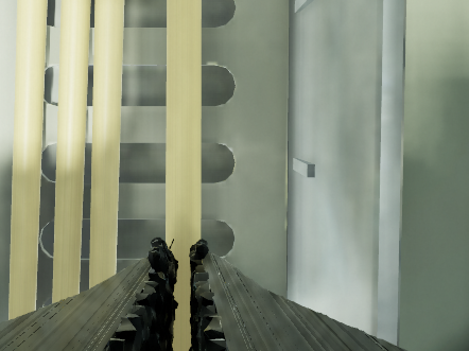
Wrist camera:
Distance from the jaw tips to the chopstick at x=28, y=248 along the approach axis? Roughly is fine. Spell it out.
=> Three centimetres.
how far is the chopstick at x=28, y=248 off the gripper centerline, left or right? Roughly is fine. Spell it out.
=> Left by four centimetres.
